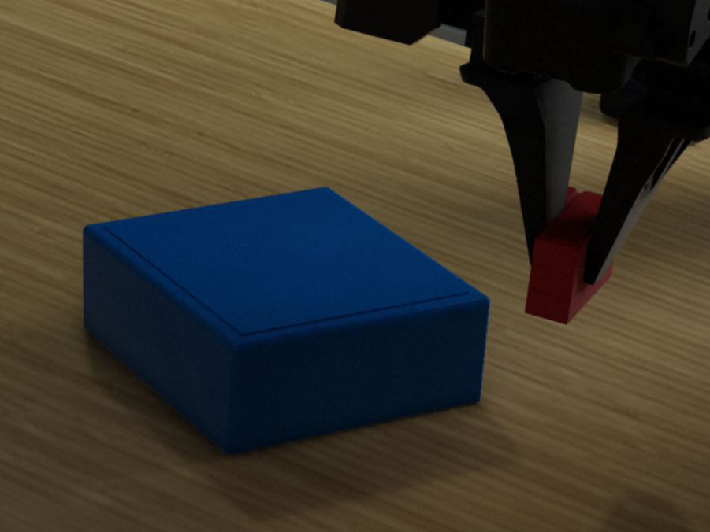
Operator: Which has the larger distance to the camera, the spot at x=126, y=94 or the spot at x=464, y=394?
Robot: the spot at x=126, y=94
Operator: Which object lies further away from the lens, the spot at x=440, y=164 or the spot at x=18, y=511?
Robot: the spot at x=440, y=164
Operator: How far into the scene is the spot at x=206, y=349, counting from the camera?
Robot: ~87.5cm
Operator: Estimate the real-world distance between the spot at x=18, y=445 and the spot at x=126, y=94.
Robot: ~33.9cm
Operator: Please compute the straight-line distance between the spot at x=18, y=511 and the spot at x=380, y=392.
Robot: ~14.5cm
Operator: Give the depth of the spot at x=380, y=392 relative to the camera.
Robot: ~90.3cm
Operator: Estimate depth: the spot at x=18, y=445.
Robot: ~87.0cm
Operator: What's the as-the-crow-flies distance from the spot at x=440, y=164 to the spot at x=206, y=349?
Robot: ~29.0cm
